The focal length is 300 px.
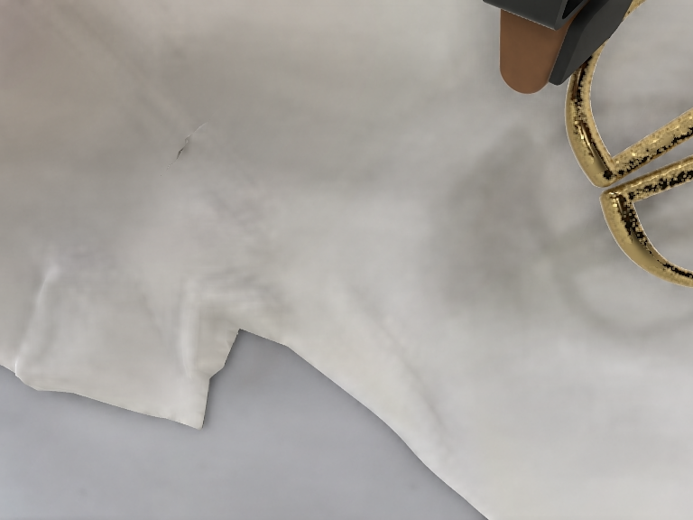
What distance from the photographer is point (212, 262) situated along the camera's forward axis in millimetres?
138

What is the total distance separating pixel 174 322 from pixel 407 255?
115 mm

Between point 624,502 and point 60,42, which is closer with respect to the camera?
point 60,42

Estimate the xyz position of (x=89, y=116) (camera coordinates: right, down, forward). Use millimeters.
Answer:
(-116, -64, 129)

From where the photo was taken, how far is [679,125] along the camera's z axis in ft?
0.318

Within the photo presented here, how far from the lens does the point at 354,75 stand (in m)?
0.127

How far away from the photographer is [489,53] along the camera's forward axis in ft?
0.412

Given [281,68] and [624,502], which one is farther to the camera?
[624,502]

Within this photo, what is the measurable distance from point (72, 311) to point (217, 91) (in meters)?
0.118

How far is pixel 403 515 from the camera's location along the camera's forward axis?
16.0cm

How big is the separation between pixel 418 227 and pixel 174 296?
118 mm

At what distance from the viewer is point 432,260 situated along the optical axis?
0.137 meters

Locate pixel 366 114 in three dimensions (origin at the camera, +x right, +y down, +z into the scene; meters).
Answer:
(0.008, -0.061, 0.129)

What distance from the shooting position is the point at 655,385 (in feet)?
0.474

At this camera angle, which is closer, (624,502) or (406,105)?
(406,105)

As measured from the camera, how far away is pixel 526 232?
0.135 meters

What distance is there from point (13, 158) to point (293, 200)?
0.436 feet

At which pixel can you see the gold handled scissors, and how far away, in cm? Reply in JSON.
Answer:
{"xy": [620, 199], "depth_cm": 10.0}
